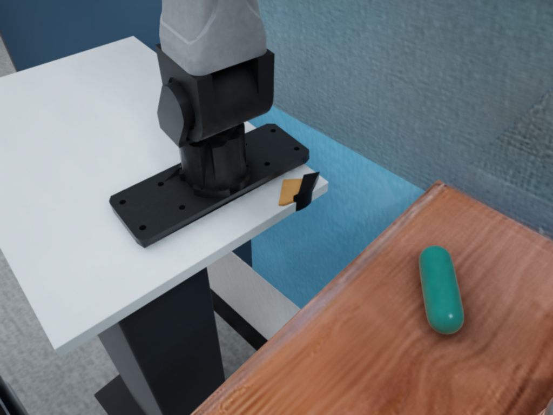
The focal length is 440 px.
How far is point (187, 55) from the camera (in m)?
0.298
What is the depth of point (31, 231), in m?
0.405
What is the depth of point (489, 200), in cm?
41.0
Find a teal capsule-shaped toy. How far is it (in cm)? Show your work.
Pixel: (445, 316)
Endpoints: (433, 245), (448, 334)
Size in the image = sqrt((448 - 433)**2 + (334 - 245)**2) = 90 px
True size ~ 6.8 cm
Distance from the camera = focal length * true size / size in the image = 440 * 6.8 / 90 = 33.2 cm
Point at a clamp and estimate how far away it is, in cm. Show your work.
Pixel: (292, 187)
Endpoints: (282, 183), (312, 192)
Size in the image = sqrt((312 - 282)**2 + (192 - 183)**2) = 31 px
True size ~ 3.1 cm
Distance from the camera = focal length * true size / size in the image = 440 * 3.1 / 31 = 44.0 cm
